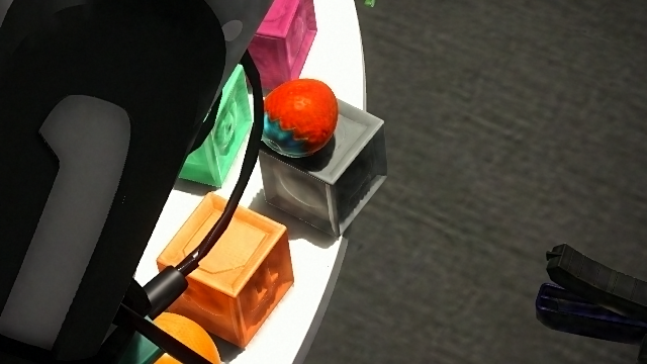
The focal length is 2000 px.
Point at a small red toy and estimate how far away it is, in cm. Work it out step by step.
Pixel: (314, 113)
Opposite edges: (298, 157), (302, 78)
Size in the image = sqrt((302 - 298)**2 + (157 - 78)**2) = 79 px
Actual size ~ 4.4 cm
Depth = focal length * actual size / size in the image = 2000 * 4.4 / 79 = 111.4 cm
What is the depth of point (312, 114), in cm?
111.7
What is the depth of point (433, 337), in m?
2.005
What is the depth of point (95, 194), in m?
0.574
